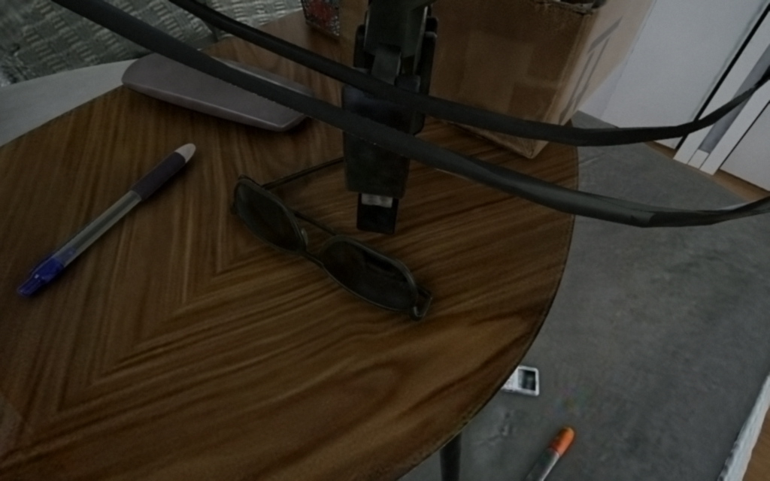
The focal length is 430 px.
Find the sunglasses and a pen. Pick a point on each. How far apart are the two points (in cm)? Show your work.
Sunglasses: at (274, 219), depth ≈ 24.5 cm
Pen: at (61, 260), depth ≈ 24.0 cm
Difference in the image plane ≈ 11.9 cm
Depth difference = 24.5 - 24.0 = 0.5 cm
Distance = sqrt(difference in the image plane^2 + depth difference^2) = sqrt(11.9^2 + 0.5^2) = 11.9 cm
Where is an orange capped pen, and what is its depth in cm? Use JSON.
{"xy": [544, 465], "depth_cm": 62.9}
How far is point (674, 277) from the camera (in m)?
0.909
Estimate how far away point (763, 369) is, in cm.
81.8
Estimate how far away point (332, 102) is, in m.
0.379
